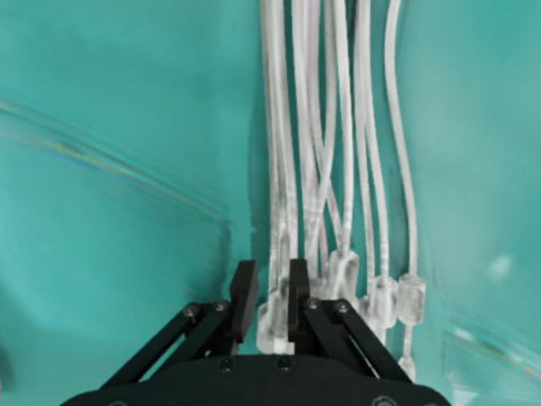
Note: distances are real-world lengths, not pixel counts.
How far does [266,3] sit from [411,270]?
0.542 feet

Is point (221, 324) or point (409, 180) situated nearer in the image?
point (221, 324)

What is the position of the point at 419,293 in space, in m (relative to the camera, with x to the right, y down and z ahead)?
(0.095, 0.058, 0.171)

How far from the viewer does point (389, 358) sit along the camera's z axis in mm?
75

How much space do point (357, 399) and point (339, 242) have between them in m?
0.111

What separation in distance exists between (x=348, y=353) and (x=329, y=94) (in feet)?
0.341

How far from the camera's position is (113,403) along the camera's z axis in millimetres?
68

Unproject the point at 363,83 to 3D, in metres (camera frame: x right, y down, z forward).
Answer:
(0.043, -0.055, 0.131)

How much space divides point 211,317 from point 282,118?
0.291 ft

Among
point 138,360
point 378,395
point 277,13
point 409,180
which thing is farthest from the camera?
point 409,180

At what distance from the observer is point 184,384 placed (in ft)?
0.230

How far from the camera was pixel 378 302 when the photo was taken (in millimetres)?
170

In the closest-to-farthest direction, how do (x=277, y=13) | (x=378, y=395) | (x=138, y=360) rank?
(x=378, y=395) → (x=138, y=360) → (x=277, y=13)

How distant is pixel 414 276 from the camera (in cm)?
17.4

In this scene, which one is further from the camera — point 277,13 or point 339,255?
point 339,255

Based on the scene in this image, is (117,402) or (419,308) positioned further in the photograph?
(419,308)

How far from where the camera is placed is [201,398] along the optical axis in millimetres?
66

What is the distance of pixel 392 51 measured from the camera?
0.132 m

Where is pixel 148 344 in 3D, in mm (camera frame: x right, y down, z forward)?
(-36, 43, 88)

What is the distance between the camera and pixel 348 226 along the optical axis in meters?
0.149

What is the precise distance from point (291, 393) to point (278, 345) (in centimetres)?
13.1

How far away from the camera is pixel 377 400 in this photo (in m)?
0.060

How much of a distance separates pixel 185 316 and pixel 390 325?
0.136 metres
